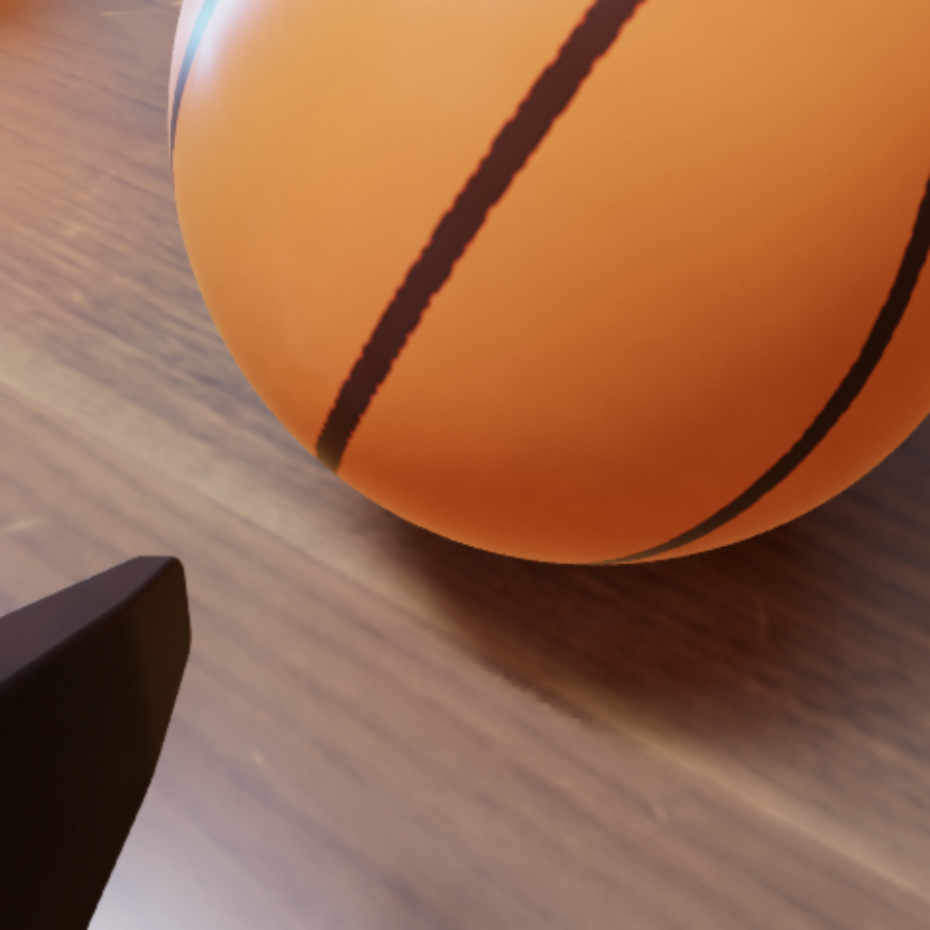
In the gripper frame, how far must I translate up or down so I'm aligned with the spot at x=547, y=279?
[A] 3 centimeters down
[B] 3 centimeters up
[B] 3 centimeters up
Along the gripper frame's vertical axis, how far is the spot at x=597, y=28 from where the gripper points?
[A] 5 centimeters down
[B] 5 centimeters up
[B] 5 centimeters up
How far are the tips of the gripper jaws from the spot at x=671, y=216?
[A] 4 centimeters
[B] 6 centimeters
[A] 4 centimeters
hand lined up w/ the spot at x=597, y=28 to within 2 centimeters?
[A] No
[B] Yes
[A] No
